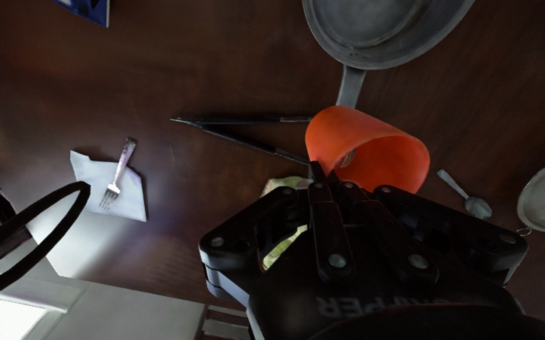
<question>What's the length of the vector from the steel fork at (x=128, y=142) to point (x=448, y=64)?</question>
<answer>51.5 cm</answer>
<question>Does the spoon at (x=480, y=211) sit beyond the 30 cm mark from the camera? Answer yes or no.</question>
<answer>Yes</answer>
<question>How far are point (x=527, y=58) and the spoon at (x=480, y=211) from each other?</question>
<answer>25.0 cm</answer>
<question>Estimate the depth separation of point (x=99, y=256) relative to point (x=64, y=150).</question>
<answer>20.0 cm</answer>
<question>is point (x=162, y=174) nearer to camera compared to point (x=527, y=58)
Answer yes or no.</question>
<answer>No</answer>
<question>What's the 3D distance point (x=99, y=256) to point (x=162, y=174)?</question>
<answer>41.0 cm</answer>
